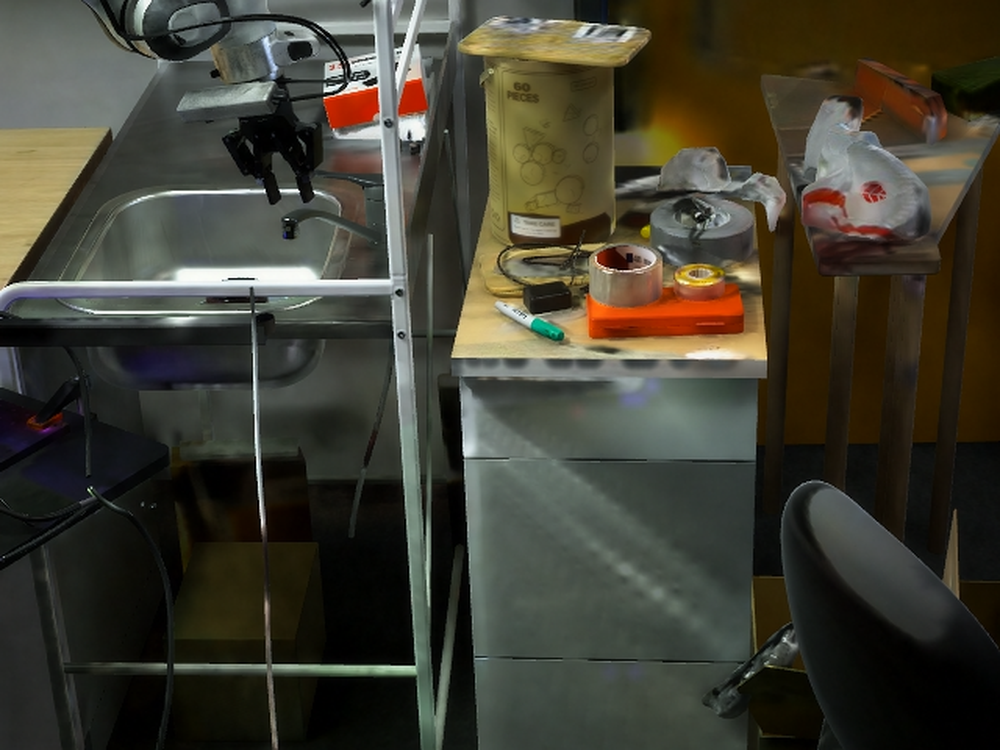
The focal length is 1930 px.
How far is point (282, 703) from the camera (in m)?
3.185
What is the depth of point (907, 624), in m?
1.842
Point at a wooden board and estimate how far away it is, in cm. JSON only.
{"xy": [541, 47], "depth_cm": 259.6}
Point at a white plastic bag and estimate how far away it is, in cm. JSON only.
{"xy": [839, 200], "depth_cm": 285.5}
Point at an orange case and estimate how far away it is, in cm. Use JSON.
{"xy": [672, 311], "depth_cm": 246.5}
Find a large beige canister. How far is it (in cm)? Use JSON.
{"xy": [546, 155], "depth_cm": 264.2}
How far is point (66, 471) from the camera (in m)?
2.380
